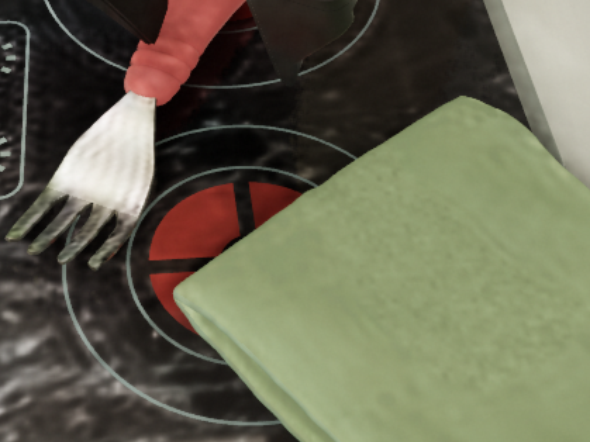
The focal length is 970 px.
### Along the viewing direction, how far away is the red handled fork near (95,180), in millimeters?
Approximately 252 mm.

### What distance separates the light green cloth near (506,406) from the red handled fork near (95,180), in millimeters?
Approximately 117 mm.

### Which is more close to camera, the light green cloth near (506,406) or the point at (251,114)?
The light green cloth near (506,406).

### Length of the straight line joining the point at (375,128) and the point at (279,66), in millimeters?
Approximately 45 mm.

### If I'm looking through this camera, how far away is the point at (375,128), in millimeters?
Approximately 275 mm.

